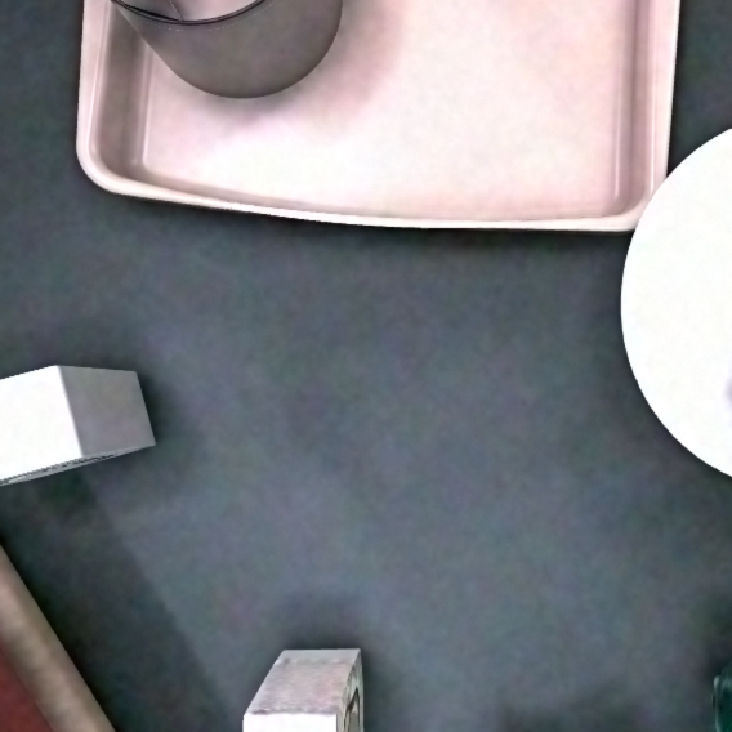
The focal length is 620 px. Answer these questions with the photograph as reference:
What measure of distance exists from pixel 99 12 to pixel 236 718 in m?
0.188

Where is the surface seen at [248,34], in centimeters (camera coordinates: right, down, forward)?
(-2.5, -7.5, 15.0)

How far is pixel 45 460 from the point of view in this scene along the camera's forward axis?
0.147 metres

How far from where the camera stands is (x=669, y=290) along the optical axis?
0.155 m

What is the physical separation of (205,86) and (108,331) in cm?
7.0

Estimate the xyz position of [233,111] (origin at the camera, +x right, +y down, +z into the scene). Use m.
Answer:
(-0.033, -0.068, 0.180)

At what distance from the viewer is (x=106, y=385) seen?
0.165 metres

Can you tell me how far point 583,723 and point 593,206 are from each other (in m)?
0.142

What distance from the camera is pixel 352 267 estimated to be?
176 millimetres

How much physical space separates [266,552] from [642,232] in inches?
5.16

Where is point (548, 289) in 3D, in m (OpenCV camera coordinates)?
(0.051, -0.021, 0.168)

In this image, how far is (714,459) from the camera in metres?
0.148

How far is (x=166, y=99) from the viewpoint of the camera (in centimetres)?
18.3

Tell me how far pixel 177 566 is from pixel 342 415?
0.060 meters

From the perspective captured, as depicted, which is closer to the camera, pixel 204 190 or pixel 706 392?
pixel 706 392

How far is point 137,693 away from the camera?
0.179 m

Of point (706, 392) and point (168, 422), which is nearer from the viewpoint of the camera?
point (706, 392)

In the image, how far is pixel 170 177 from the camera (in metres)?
0.181

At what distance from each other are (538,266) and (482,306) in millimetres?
19

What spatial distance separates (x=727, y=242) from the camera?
0.157m
